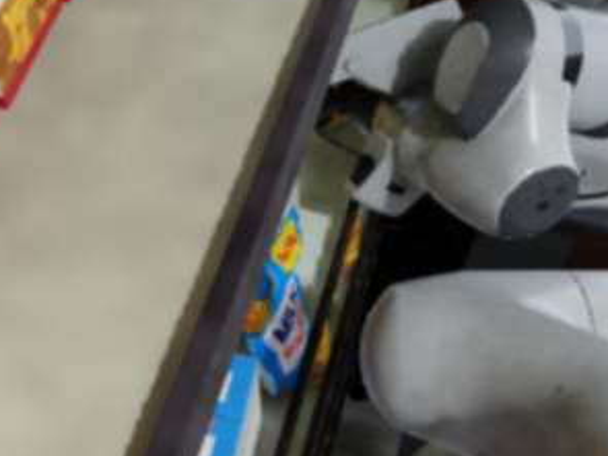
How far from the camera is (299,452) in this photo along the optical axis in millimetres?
989

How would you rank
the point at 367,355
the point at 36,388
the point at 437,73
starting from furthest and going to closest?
1. the point at 437,73
2. the point at 367,355
3. the point at 36,388

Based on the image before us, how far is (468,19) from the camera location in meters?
0.608

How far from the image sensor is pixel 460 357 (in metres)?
0.454

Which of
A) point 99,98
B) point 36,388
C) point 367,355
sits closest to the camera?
point 36,388

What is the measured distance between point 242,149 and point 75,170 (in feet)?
0.283

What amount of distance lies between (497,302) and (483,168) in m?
0.165

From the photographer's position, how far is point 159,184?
0.391 metres

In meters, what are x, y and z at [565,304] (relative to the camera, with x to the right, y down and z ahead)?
(0.152, 0.045, 0.479)

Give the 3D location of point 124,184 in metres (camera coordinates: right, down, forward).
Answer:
(-0.090, -0.022, 0.391)

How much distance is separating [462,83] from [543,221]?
122 millimetres

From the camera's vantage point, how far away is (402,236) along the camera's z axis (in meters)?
1.687

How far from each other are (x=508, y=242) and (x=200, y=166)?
0.812 m

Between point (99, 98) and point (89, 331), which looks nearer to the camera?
point (89, 331)

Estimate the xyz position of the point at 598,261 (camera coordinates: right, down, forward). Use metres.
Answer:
(0.631, 0.071, 1.767)

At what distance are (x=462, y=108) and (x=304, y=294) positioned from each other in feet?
0.852

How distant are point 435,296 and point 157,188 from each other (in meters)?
0.192

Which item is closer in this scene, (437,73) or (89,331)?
(89,331)

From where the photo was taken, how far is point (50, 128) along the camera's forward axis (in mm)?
412

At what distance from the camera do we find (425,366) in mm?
466

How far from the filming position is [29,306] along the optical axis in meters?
0.350

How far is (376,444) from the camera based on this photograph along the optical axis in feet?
5.852
